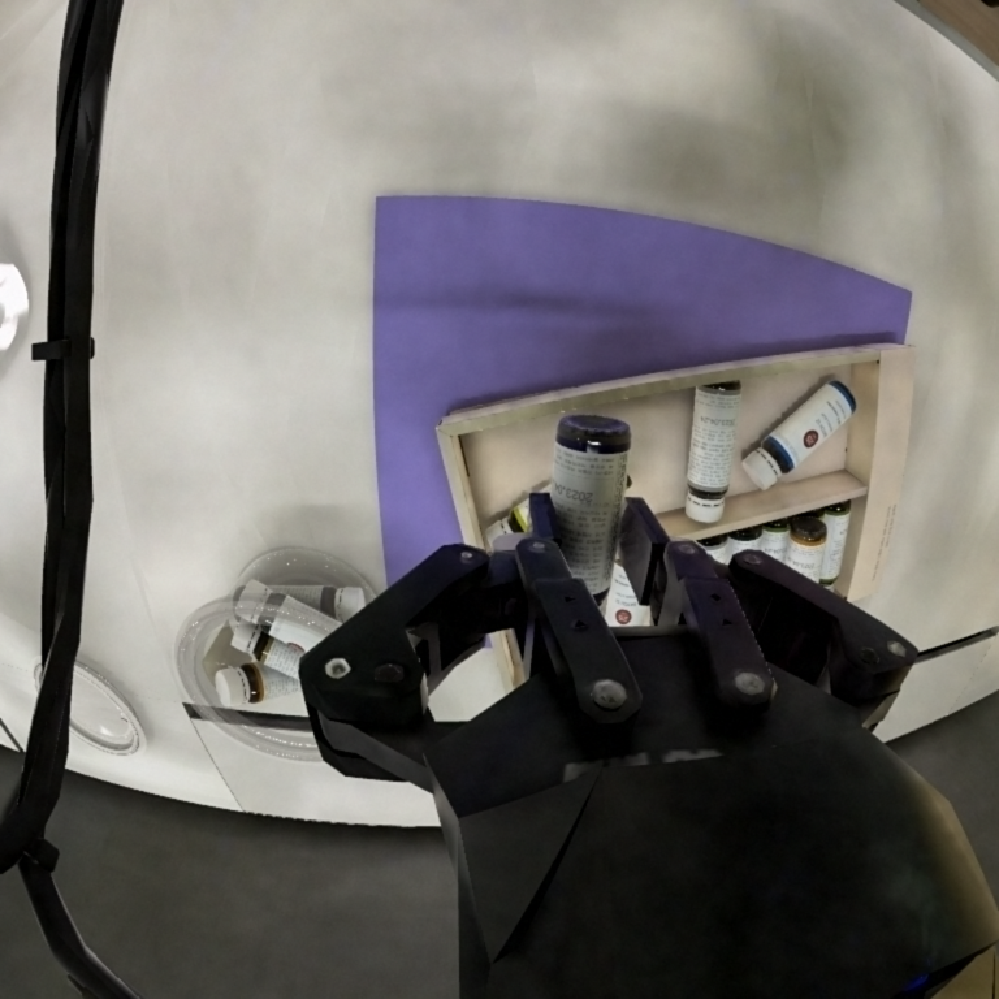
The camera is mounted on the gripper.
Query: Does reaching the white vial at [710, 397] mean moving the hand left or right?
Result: right
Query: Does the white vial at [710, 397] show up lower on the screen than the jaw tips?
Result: no
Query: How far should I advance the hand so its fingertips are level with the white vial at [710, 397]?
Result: about 7.3 cm
